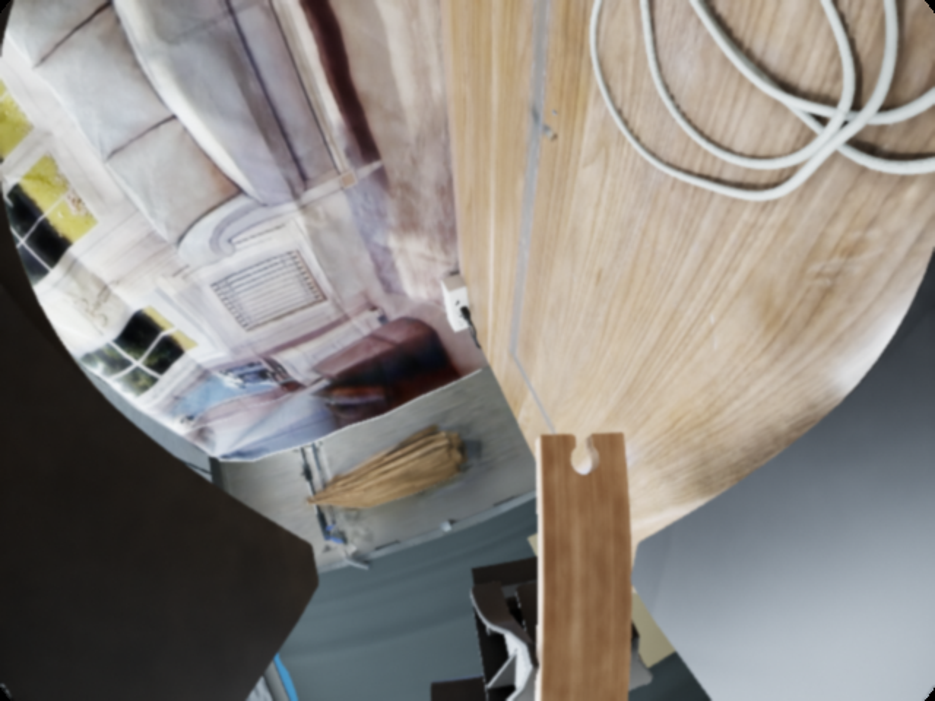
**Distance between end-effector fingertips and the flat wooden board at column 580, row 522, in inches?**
3.4in

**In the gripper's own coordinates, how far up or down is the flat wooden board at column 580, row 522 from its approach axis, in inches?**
1.0in down

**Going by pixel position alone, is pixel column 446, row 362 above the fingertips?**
yes

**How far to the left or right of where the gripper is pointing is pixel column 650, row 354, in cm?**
14.9cm right

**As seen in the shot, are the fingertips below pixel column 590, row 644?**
no

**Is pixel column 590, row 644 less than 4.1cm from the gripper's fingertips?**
no

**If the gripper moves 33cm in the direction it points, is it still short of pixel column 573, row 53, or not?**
no

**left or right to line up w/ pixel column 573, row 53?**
right

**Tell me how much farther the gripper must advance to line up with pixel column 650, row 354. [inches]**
9.0in

